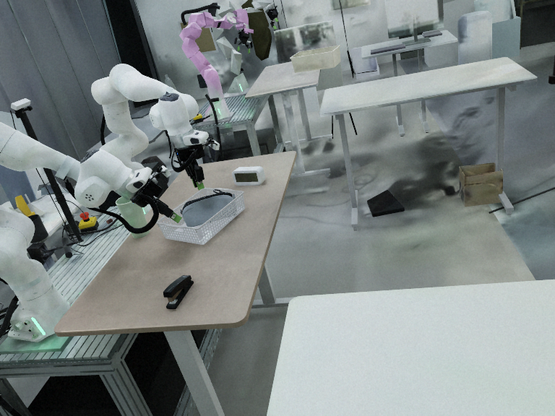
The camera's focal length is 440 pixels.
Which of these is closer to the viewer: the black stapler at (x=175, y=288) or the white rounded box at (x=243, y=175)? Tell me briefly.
Going with the black stapler.
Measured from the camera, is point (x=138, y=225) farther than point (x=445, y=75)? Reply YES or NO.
NO.
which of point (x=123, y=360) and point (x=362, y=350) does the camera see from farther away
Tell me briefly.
That's point (x=123, y=360).
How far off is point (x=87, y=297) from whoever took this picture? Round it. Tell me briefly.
1.4m, roughly.
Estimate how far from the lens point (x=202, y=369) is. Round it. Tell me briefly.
I'd say 1.5m.
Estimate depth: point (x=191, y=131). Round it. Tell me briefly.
1.6m, roughly.
